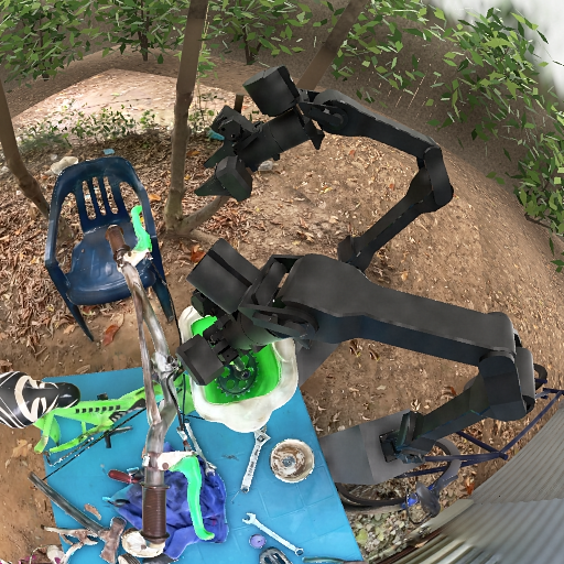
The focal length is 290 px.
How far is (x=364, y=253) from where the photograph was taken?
610 mm

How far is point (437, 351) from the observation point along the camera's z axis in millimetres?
223

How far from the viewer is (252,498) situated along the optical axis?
1.820 ft

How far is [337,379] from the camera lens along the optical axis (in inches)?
59.29

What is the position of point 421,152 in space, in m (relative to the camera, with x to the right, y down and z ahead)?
(0.233, -0.216, 0.408)

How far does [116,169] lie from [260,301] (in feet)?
4.111

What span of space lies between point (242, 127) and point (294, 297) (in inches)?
11.46

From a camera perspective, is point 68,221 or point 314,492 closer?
point 314,492

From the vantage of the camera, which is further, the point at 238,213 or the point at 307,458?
the point at 238,213

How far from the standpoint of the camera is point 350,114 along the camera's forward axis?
35.5 cm

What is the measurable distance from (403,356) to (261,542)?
145.9 centimetres

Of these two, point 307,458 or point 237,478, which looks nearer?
point 237,478

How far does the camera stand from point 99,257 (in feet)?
3.842

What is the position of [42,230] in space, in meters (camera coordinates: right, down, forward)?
(-1.722, -0.368, 1.540)

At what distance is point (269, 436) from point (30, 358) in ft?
4.741

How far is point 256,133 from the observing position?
0.388 metres

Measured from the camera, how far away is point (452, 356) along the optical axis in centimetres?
21.9
